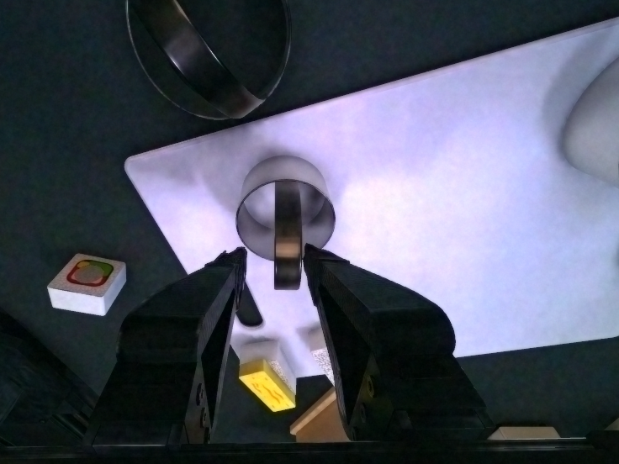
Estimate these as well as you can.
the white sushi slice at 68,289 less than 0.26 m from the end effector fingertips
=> yes
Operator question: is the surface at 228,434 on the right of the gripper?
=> no
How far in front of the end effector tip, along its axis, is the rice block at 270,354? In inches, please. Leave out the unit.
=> 1.7
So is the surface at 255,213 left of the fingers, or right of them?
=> left
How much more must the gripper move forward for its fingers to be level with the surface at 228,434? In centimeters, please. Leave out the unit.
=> 8.1
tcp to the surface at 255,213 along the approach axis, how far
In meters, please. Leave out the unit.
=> 0.052
